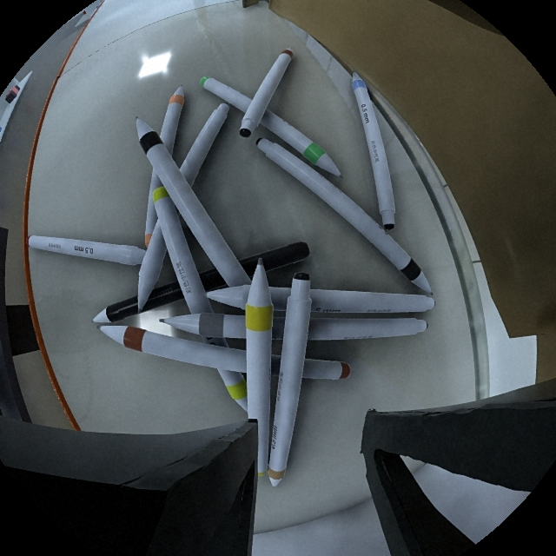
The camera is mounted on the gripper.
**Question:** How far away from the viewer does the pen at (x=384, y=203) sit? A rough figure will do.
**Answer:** 4 inches

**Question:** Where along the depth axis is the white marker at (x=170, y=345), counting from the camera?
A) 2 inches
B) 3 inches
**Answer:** B

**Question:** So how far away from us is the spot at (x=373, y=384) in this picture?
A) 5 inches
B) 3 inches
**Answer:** A

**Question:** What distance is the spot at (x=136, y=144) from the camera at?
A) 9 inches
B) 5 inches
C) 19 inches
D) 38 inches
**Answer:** B

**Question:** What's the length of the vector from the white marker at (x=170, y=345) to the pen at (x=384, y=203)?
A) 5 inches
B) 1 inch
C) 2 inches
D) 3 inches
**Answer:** A

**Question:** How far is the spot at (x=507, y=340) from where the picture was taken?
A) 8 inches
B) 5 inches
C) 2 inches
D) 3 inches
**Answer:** B

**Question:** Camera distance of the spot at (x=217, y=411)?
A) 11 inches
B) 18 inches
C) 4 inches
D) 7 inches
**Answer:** C

